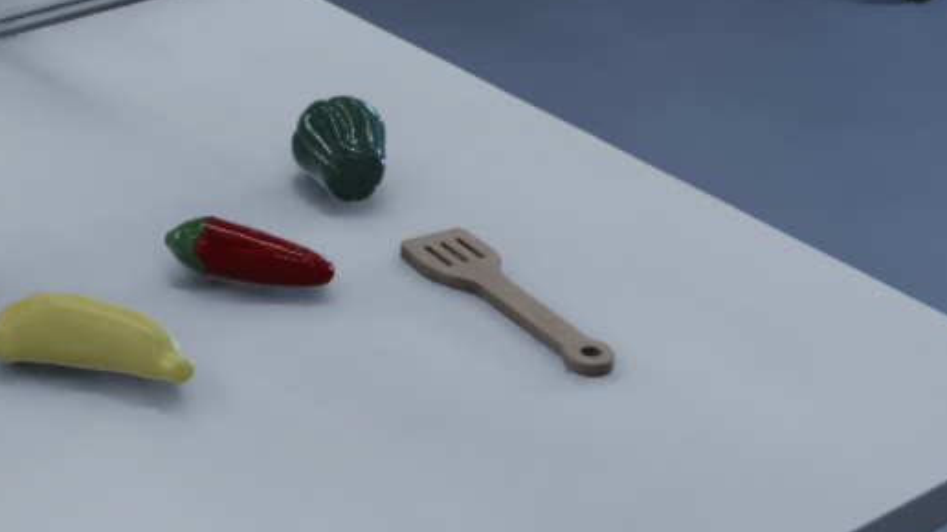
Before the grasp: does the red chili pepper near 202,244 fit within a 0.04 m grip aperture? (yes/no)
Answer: Yes.
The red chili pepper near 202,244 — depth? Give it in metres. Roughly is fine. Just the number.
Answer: 1.5
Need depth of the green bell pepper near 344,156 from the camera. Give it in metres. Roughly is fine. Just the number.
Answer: 1.5
